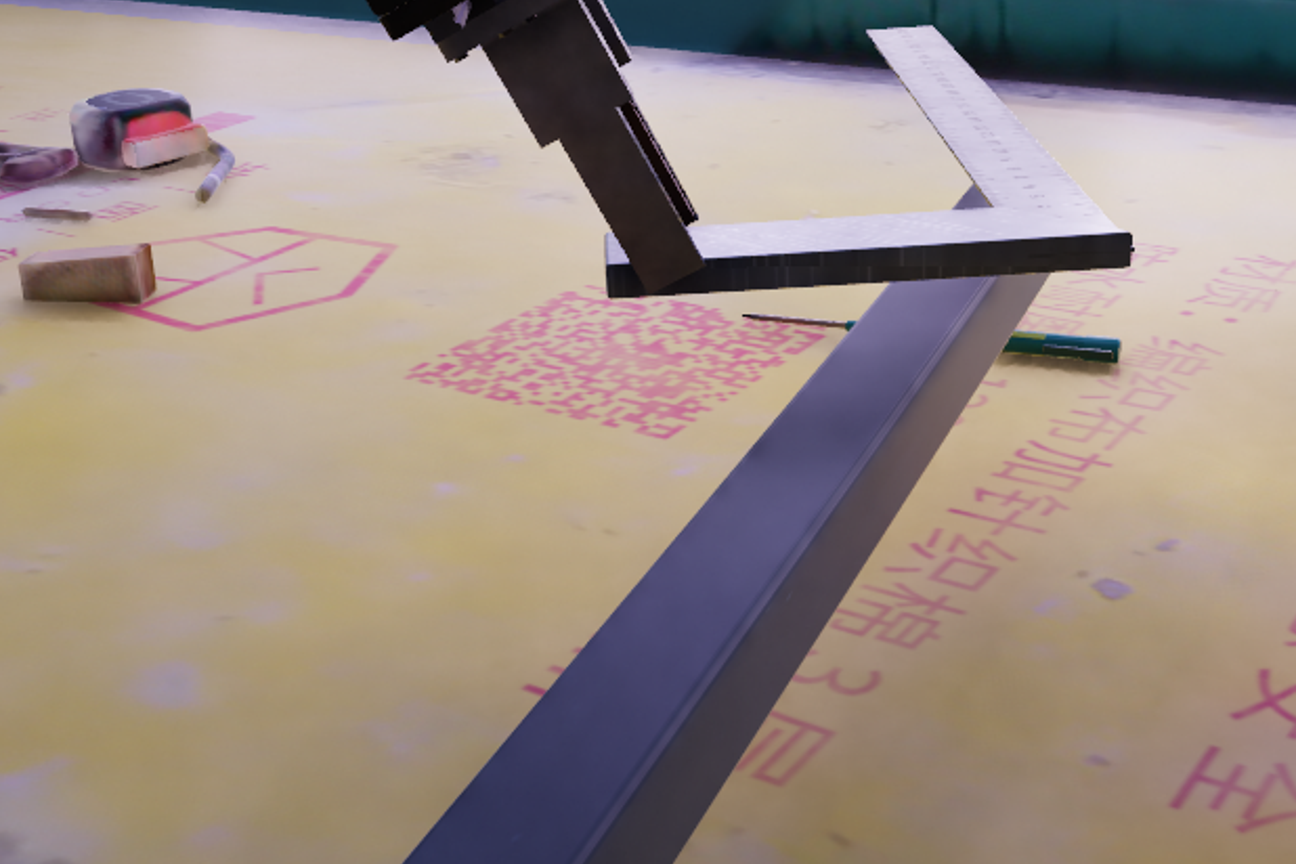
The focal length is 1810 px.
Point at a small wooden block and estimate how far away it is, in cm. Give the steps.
Location: (72, 269)
Edge pixels: (21, 282), (154, 272)
Size in the image = √((154 - 21)² + (282 - 272)²) = 133 px
Physical size ≈ 6.8 cm
Depth = focal length × physical size / size in the image = 1810 × 6.8 / 133 = 92.5 cm
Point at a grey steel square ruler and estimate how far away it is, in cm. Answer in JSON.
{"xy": [1062, 238], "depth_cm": 46.0}
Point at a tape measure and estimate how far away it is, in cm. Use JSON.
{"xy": [131, 126], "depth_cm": 113.8}
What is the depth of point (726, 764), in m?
0.367
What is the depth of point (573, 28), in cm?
43.3
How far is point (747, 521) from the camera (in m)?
0.411
